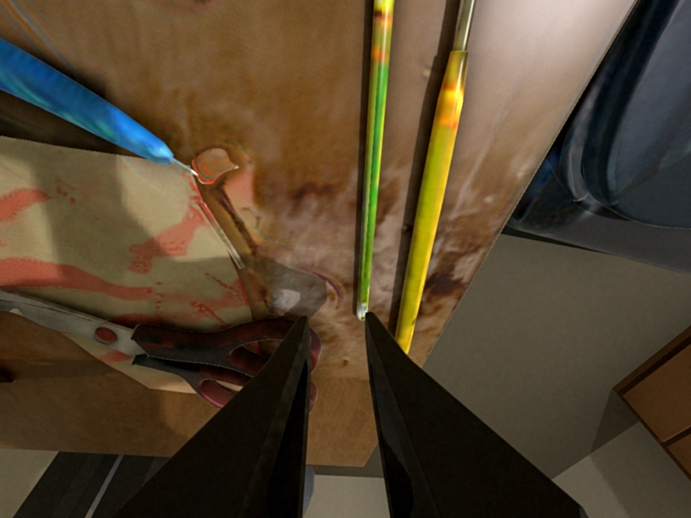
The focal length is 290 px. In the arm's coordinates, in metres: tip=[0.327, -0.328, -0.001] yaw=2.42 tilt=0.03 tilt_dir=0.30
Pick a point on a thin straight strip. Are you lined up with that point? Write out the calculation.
Thin straight strip: pixel (211, 218)
Spot straight below the gripper: (336, 279)
Offset right in the picture ≈ -0.047 m
Offset up in the picture ≈ 0.035 m
Picture right, in the arm's axes = (cos(yaw), sin(yaw)) = (cos(2.42), sin(2.42)) = (-0.751, 0.661)
Picture up, in the arm's axes = (-sin(yaw), cos(yaw)) = (-0.661, -0.751)
Move = offset right × picture right + offset up × picture up = -0.047 × (-0.751, 0.661) + 0.035 × (-0.661, -0.751) = (0.012, -0.057) m
New position = tip + move = (0.327, -0.328) + (0.012, -0.057) = (0.339, -0.385) m
Distance to move = √(0.012² + (-0.057)²) = 0.058 m
Lined up (within 0.02 m)? 0.058 ≥ 0.02, so no
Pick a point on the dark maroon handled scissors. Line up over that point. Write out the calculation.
Dark maroon handled scissors: pixel (152, 348)
Spot straight below the gripper: (336, 279)
Offset right in the picture ≈ -0.088 m
Offset up in the picture ≈ -0.026 m
Picture right, in the arm's axes = (cos(yaw), sin(yaw)) = (cos(2.42), sin(2.42)) = (-0.751, 0.661)
Picture up, in the arm's axes = (-sin(yaw), cos(yaw)) = (-0.661, -0.751)
Move = offset right × picture right + offset up × picture up = -0.088 × (-0.751, 0.661) + (-0.026) × (-0.661, -0.751) = (0.083, -0.039) m
New position = tip + move = (0.327, -0.328) + (0.083, -0.039) = (0.410, -0.367) m
Distance to move = √(0.083² + (-0.039)²) = 0.092 m
Lined up to begin with (within 0.02 m)? 0.092 ≥ 0.02, so no
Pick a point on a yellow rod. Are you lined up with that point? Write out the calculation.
Yellow rod: pixel (432, 192)
Spot straight below the gripper: (336, 279)
Offset right in the picture ≈ 0.036 m
Offset up in the picture ≈ 0.044 m
Picture right, in the arm's axes = (cos(yaw), sin(yaw)) = (cos(2.42), sin(2.42)) = (-0.751, 0.661)
Picture up, in the arm's axes = (-sin(yaw), cos(yaw)) = (-0.661, -0.751)
Move = offset right × picture right + offset up × picture up = 0.036 × (-0.751, 0.661) + 0.044 × (-0.661, -0.751) = (-0.056, -0.009) m
New position = tip + move = (0.327, -0.328) + (-0.056, -0.009) = (0.271, -0.337) m
Distance to move = √((-0.056)² + (-0.009)²) = 0.057 m
Lined up (within 0.02 m)? 0.057 ≥ 0.02, so no
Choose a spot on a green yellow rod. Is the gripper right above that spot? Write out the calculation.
Green yellow rod: pixel (381, 14)
Spot straight below the gripper: (336, 279)
Offset right in the picture ≈ 0.017 m
Offset up in the picture ≈ 0.092 m
Picture right, in the arm's axes = (cos(yaw), sin(yaw)) = (cos(2.42), sin(2.42)) = (-0.751, 0.661)
Picture up, in the arm's axes = (-sin(yaw), cos(yaw)) = (-0.661, -0.751)
Move = offset right × picture right + offset up × picture up = 0.017 × (-0.751, 0.661) + 0.092 × (-0.661, -0.751) = (-0.074, -0.058) m
New position = tip + move = (0.327, -0.328) + (-0.074, -0.058) = (0.253, -0.386) m
Distance to move = √((-0.074)² + (-0.058)²) = 0.094 m
Lined up (within 0.02 m)? 0.094 ≥ 0.02, so no
